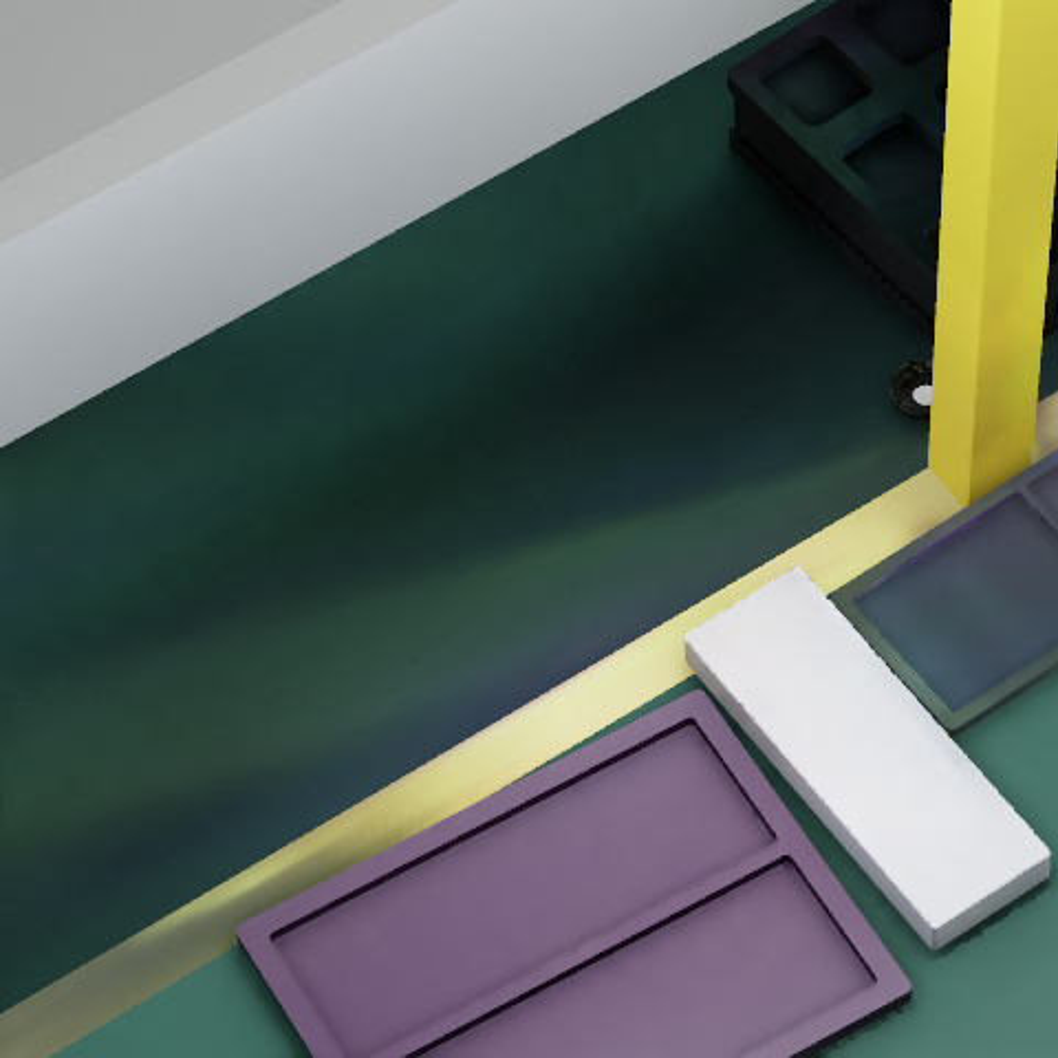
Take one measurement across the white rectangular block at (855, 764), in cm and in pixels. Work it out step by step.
Real span ≈ 8.6 cm
Endpoints: (809, 804), (923, 706)
Span in pixels = √((923 − 809)² + (804 − 706)²) = 150 px
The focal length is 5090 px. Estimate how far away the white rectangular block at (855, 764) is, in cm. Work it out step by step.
Depth = focal length × real span ÷ span in pixels = 5090 × 8.6 ÷ 150 = 291.8 cm
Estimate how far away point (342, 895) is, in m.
2.819
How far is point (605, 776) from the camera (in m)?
2.871
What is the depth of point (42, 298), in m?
2.371
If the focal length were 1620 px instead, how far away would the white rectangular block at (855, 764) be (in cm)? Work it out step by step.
Depth = focal length × real span ÷ span in pixels = 1620 × 8.6 ÷ 150 = 92.9 cm
